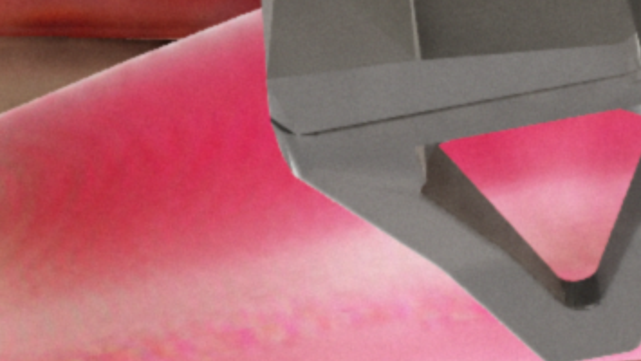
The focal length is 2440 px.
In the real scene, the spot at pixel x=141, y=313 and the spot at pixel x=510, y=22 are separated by 4.4 inches, point to point.
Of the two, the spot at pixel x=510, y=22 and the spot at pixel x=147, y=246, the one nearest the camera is the spot at pixel x=510, y=22.
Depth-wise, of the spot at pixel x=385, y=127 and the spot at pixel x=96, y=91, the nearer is the spot at pixel x=385, y=127.
